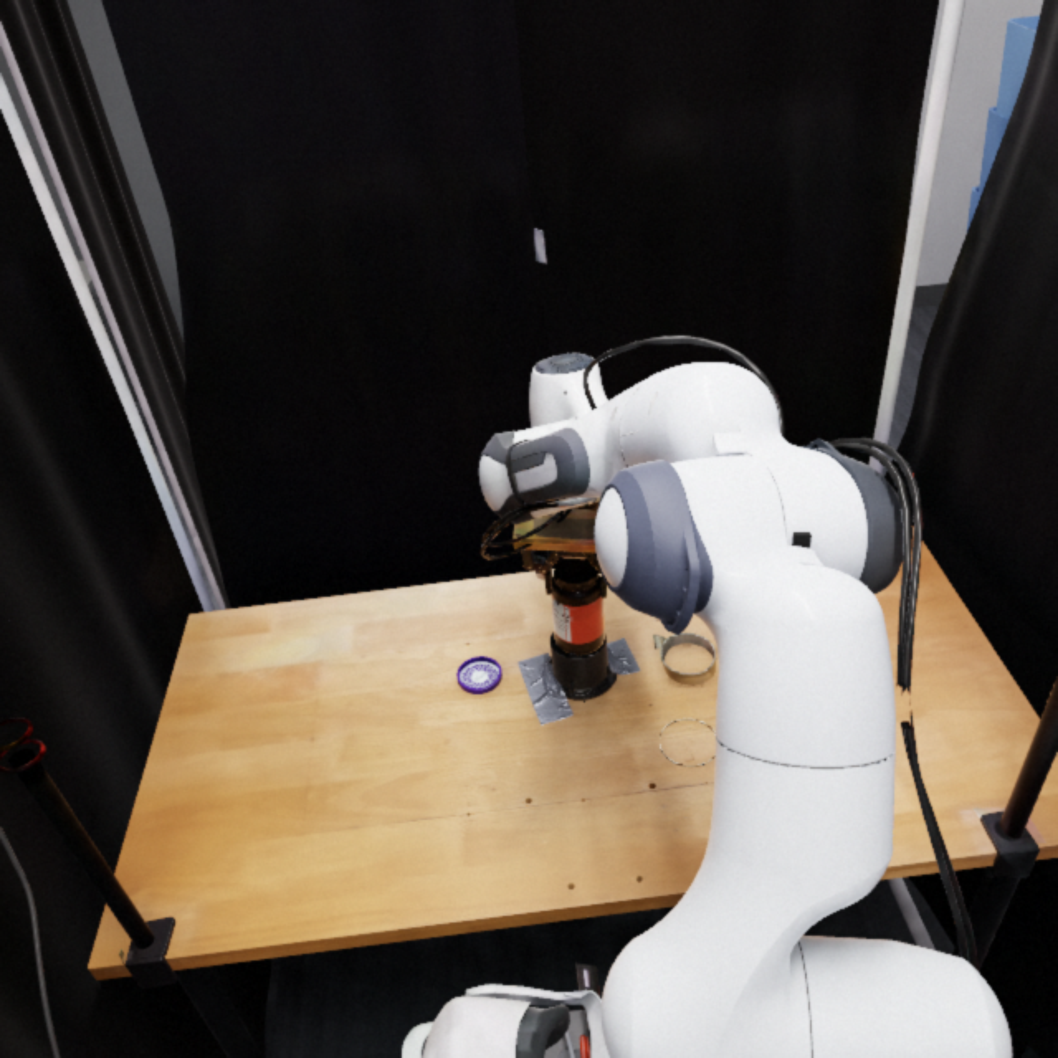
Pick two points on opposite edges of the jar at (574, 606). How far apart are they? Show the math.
Physical span ≈ 7.1 cm
Endpoints: (552, 608), (604, 604)
Span in the image = sqrt((604 - 552)^2 + (608 - 604)^2) = 52 px
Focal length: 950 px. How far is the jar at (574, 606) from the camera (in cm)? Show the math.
Distance = focal length * physical span / span in the image = 950 * 7.1 / 52 = 129.7 cm
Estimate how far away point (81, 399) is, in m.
1.30
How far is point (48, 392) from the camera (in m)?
1.25
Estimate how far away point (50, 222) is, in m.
1.42
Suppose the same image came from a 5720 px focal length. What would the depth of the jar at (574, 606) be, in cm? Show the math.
Distance = focal length * physical span / span in the image = 5720 * 7.1 / 52 = 781.0 cm
